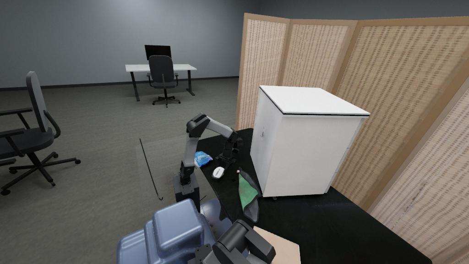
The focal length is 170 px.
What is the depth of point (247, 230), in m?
0.423
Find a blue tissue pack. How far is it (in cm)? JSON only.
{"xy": [203, 159], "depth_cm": 117.0}
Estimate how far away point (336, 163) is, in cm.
86.4
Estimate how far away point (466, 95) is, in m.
0.825
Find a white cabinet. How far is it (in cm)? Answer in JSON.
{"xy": [313, 126], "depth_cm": 72.8}
